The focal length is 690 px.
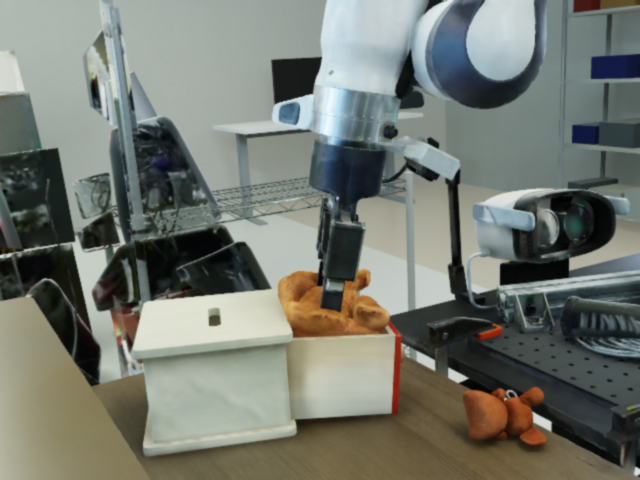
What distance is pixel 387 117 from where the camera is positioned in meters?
0.67

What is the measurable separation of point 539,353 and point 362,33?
16.60 inches

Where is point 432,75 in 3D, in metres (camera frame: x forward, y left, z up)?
(0.613, -0.100, 0.146)

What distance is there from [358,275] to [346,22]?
0.28 metres

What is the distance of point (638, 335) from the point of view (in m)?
0.78

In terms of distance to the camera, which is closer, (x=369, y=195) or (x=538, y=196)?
(x=369, y=195)

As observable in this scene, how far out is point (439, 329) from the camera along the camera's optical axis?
815mm

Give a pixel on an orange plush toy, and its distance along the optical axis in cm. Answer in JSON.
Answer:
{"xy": [514, 416], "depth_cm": 65.7}

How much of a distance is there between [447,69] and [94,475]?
1.358 feet

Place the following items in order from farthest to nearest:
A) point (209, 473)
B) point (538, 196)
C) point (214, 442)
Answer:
point (538, 196) → point (214, 442) → point (209, 473)

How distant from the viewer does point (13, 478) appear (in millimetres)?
418

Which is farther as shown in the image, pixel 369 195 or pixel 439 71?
pixel 369 195

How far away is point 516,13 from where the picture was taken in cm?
57.5

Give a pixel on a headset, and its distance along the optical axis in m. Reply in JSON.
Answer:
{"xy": [505, 217], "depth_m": 0.917}

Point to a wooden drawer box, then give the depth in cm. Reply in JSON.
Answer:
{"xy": [215, 396], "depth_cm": 67.4}

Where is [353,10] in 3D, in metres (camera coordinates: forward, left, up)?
(0.637, -0.031, 0.211)

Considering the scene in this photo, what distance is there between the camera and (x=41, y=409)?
50.4 cm

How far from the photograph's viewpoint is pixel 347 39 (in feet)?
2.11

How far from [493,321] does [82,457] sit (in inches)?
25.05

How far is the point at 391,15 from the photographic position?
63.9 cm
